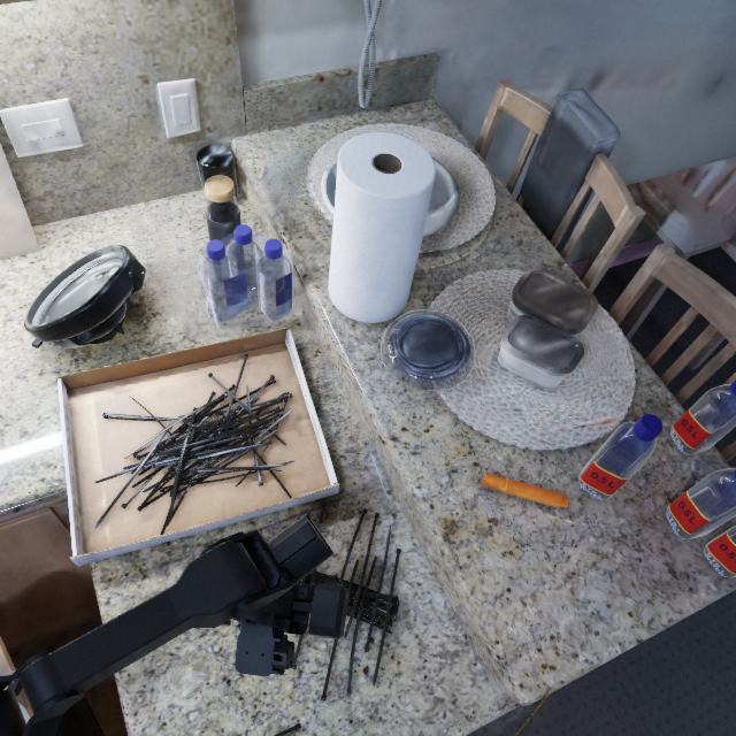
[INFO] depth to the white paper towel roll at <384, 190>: 0.90 m
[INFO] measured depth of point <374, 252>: 0.98 m
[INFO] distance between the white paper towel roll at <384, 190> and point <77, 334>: 0.57 m
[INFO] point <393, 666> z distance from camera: 0.93 m
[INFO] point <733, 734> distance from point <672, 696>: 0.17 m
